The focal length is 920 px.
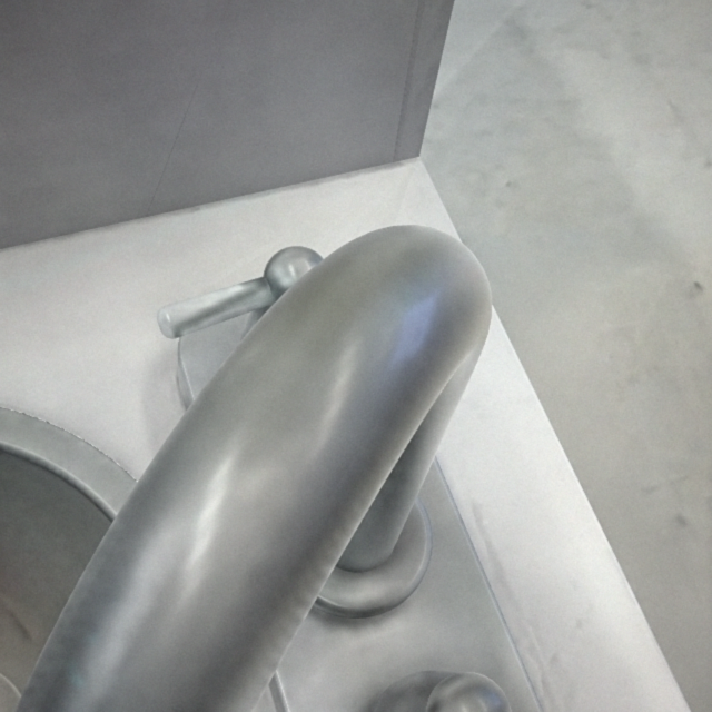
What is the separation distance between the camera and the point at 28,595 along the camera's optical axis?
0.913 feet

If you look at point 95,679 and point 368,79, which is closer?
point 95,679

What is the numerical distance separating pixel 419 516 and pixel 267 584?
155 millimetres

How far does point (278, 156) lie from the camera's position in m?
0.287

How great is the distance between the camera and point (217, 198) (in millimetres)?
294

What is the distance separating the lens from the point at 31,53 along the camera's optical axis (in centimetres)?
22.3

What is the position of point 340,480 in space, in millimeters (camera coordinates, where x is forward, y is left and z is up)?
(79, 1, -11)

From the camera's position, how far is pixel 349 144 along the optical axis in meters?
0.294

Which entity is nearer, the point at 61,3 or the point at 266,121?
the point at 61,3

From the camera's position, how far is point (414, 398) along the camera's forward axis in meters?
0.087

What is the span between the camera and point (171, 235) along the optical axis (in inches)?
11.33

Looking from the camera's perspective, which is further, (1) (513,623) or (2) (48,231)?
(2) (48,231)

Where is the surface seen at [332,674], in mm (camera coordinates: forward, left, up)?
(213, 6, -73)

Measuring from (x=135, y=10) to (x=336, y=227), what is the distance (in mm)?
96

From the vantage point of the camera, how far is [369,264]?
93mm

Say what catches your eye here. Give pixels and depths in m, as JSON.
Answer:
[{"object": "tap spout", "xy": [236, 555], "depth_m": 0.075}]

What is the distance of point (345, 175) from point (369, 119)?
0.080 feet

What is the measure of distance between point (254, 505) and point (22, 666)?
0.778 feet
